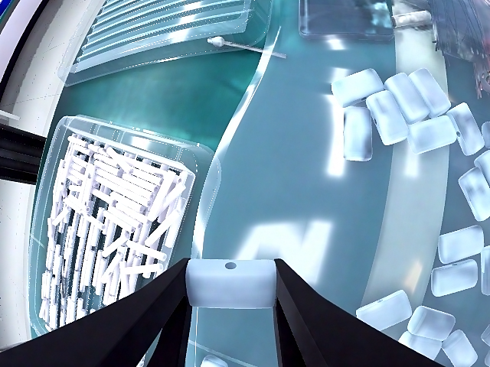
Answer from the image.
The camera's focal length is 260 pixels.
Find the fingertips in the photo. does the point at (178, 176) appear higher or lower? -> higher
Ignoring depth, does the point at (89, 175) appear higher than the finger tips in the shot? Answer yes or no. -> yes
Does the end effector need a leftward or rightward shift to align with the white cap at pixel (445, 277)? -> right
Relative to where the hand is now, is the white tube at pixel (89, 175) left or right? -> left
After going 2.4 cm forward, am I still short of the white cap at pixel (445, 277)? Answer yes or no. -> no
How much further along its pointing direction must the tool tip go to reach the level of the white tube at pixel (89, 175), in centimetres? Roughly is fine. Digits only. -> 12
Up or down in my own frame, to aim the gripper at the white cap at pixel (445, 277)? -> down
